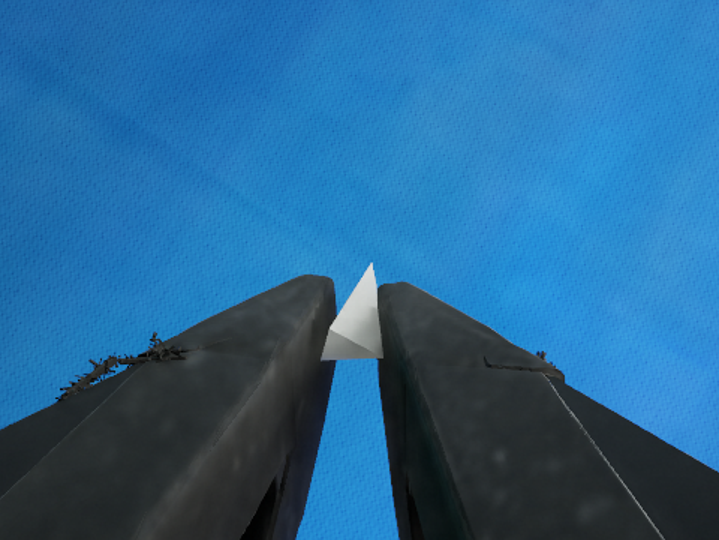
| point <694, 441> / the pointed pale wedge located at <354, 320> distance | 0.28 m. |
| depth excess of point <522, 282> over the pointed pale wedge located at <354, 320> | 0.26 m. |
| distance camera to point <39, 438> | 0.06 m. |
| point <397, 204> depth (from camera) | 0.36 m. |
